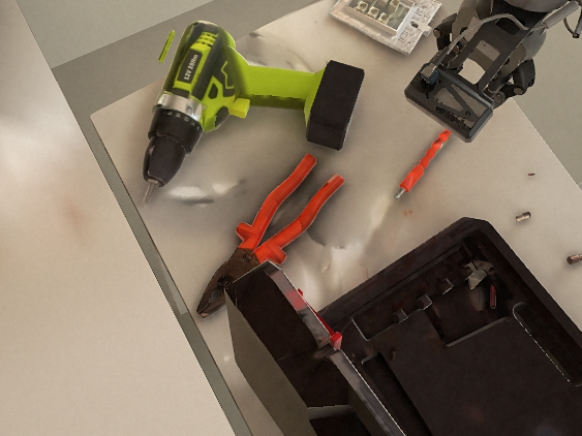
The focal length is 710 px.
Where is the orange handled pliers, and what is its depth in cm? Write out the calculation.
Location: (282, 193)
Opposite edges: (240, 223), (286, 257)
Apparent size = sqrt((286 - 240)^2 + (257 - 223)^2) = 57 px
Physical size: about 6.1 cm
Depth = focal length * physical size / apparent size = 710 * 6.1 / 57 = 76.0 cm
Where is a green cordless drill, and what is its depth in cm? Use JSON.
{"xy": [219, 82], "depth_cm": 77.2}
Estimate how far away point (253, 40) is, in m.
0.853
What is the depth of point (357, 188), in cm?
78.9
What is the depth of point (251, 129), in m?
0.812
